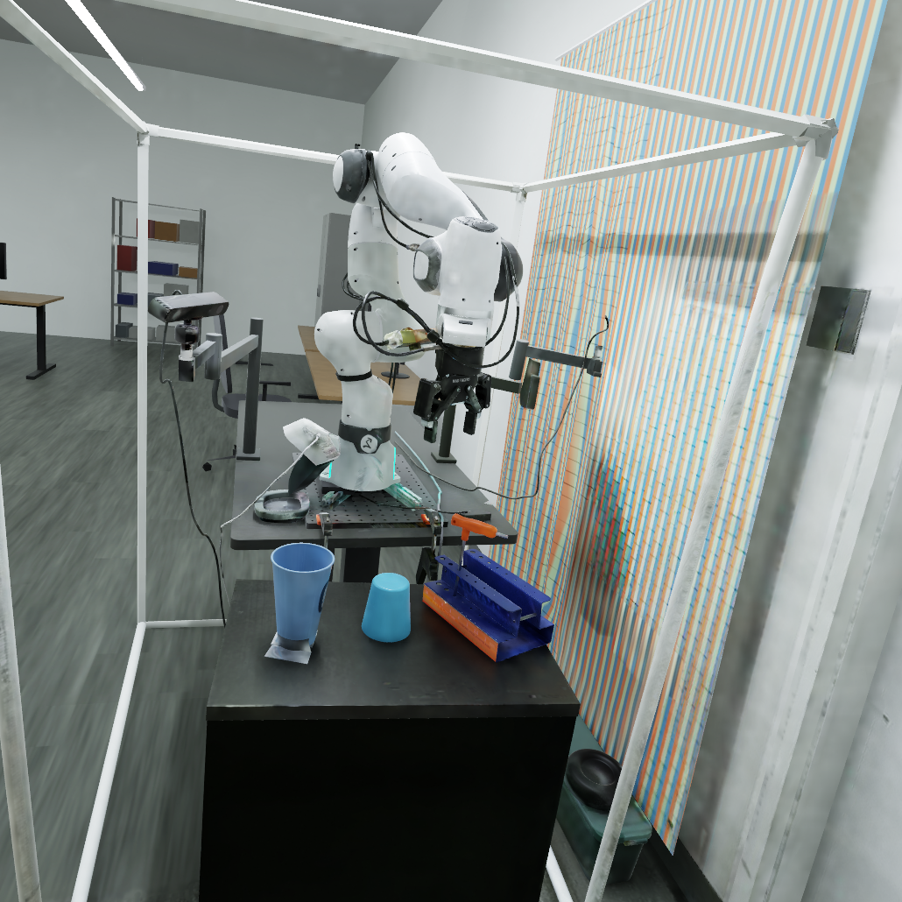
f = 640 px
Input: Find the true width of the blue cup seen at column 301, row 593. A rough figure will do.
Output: 8 cm
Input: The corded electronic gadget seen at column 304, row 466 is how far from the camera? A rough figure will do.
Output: 137 cm
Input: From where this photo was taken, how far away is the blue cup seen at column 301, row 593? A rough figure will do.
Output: 89 cm
